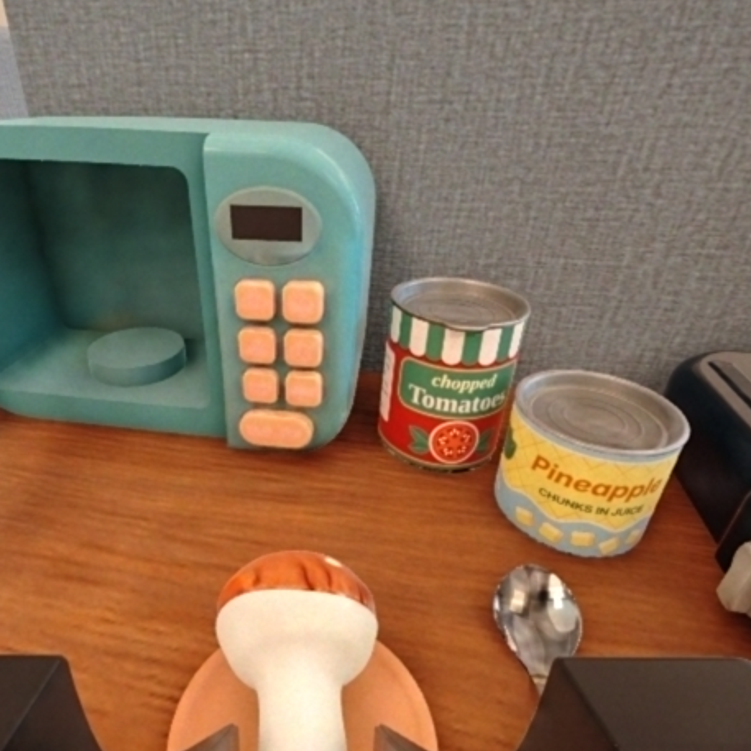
The gripper's remaining advance to be level with the small spoon is 5.9 centimeters.
To reach the small spoon, the hand has to go right.
The lateral and vertical move bringing the gripper in line with the spot at 732,209 is 22.8 centimeters to the right and 13.9 centimeters up.
